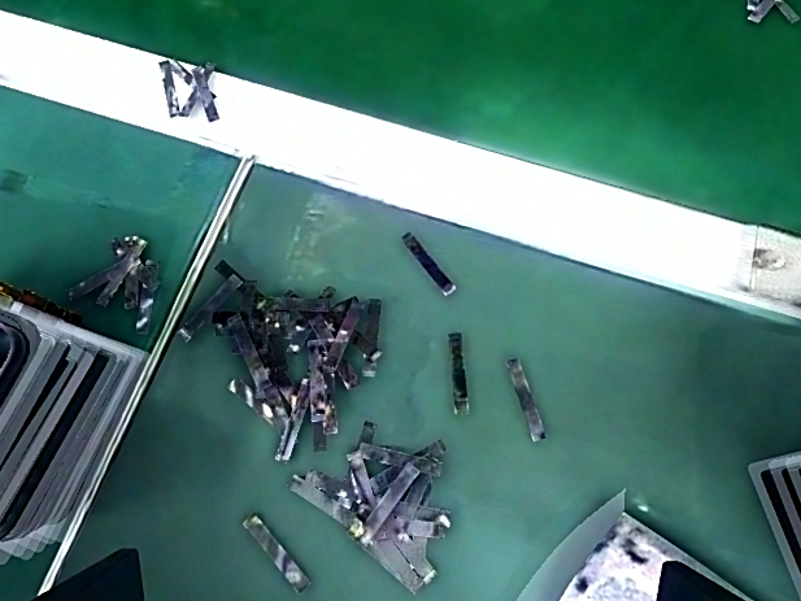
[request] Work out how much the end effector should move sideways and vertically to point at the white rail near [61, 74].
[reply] Left by 22.1 cm and up by 12.6 cm
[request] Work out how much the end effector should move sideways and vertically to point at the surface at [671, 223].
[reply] Right by 16.2 cm and up by 3.6 cm
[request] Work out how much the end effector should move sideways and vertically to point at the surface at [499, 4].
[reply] Right by 7.0 cm and up by 17.5 cm
